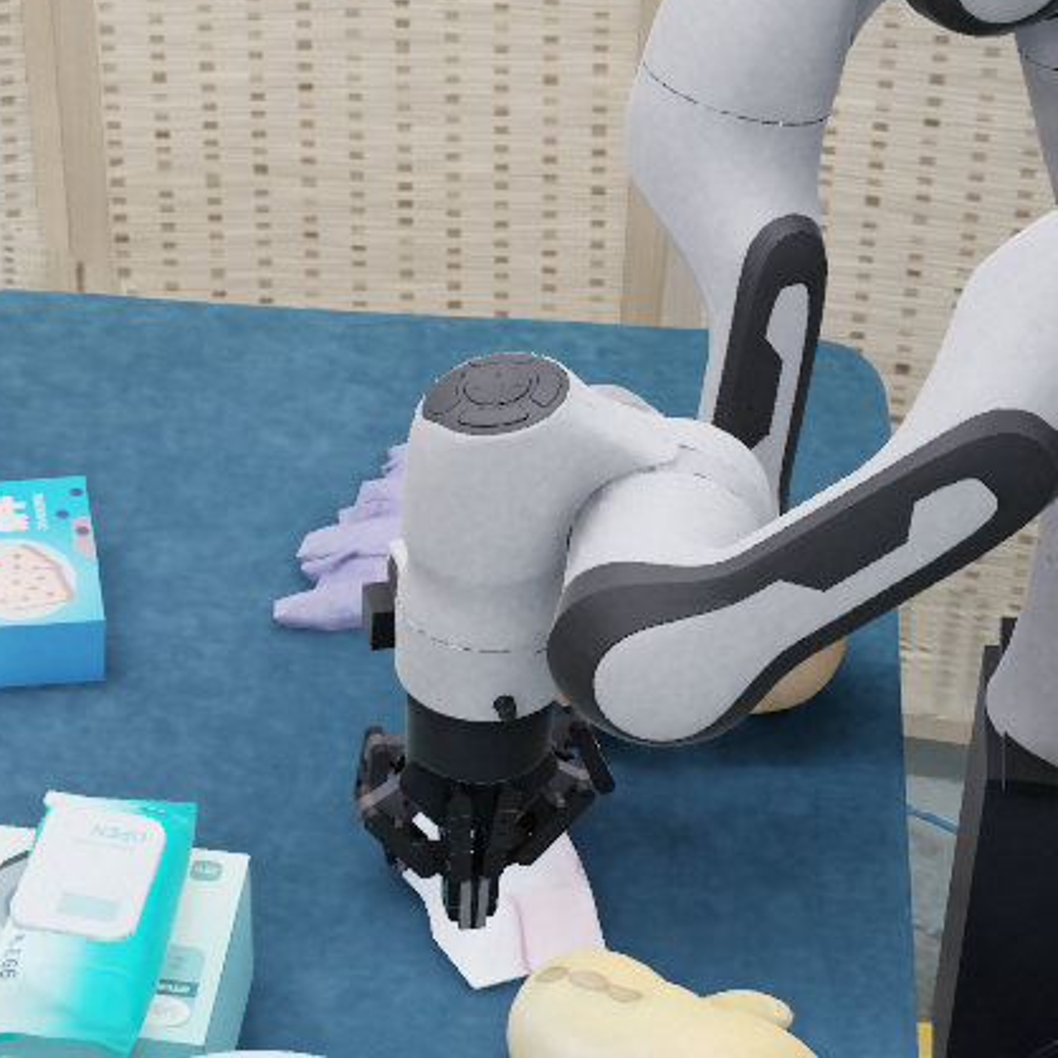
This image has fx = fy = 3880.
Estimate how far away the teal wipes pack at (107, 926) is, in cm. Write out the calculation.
Physical span: about 9.4 cm
Edge pixels: (10, 902), (169, 942)
Span in pixels = sqrt((169 - 10)^2 + (942 - 902)^2) = 164 px
Depth = focal length * physical span / span in pixels = 3880 * 9.4 / 164 = 222.4 cm
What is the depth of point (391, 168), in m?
3.308
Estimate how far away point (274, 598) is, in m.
2.655
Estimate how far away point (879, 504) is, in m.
1.746
